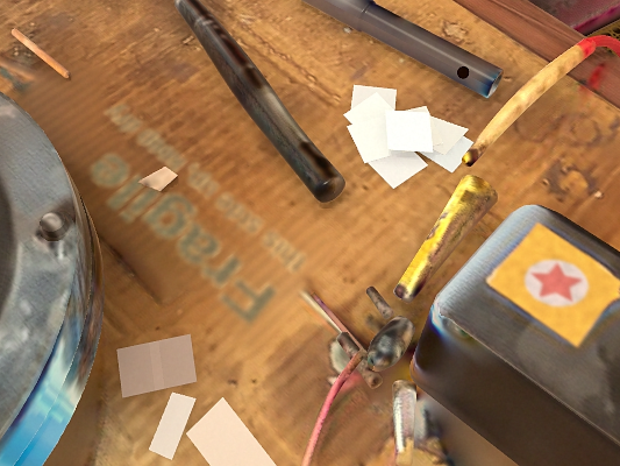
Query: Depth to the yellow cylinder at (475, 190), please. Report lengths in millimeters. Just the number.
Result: 255
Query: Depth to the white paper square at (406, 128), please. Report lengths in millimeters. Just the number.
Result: 296
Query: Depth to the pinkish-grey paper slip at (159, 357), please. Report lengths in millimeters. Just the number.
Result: 254
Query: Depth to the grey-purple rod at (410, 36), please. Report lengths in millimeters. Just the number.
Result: 316
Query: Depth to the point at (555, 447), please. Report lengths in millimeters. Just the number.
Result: 206
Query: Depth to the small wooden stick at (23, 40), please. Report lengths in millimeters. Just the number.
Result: 323
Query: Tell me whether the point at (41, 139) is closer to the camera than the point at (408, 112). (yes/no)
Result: Yes.
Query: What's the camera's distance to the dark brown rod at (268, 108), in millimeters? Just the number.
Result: 294
